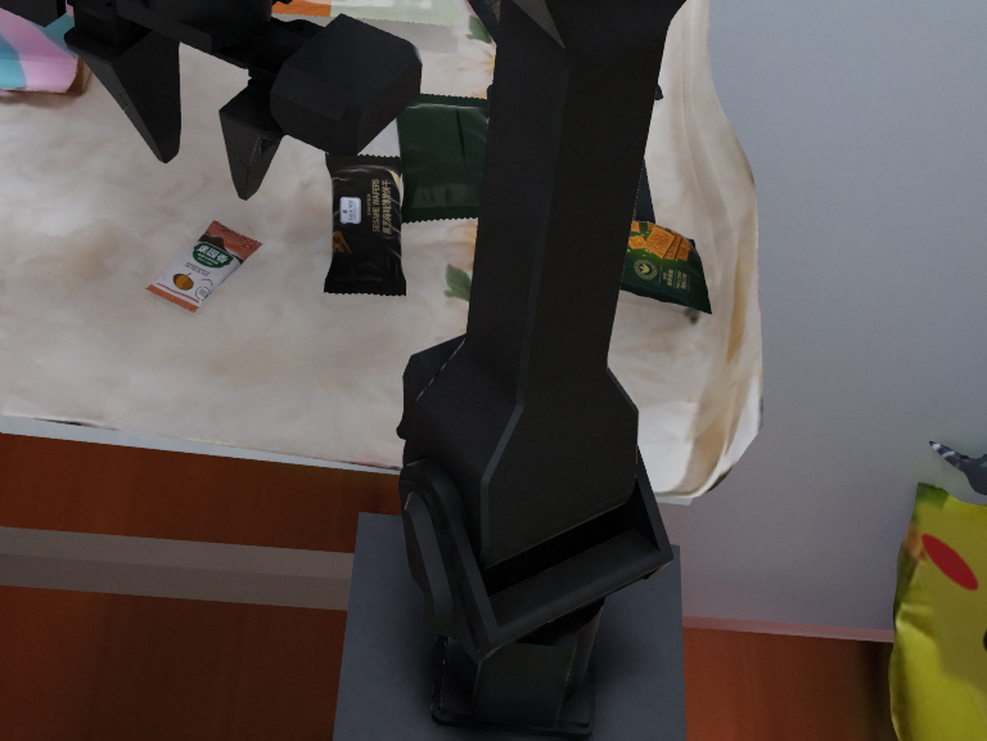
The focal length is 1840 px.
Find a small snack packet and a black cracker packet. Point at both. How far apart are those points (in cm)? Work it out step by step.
Small snack packet: pixel (203, 279), depth ~ 85.9 cm
Black cracker packet: pixel (373, 260), depth ~ 87.5 cm
Gap in the image plane ~ 7.9 cm
Depth gap = 87.5 - 85.9 = 1.6 cm
Straight-line distance = sqrt(gap in the image plane**2 + depth gap**2) = sqrt(7.9**2 + 1.6**2) = 8.1 cm
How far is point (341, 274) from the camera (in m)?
0.872
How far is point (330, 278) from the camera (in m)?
0.872
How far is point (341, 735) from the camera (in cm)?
71.6
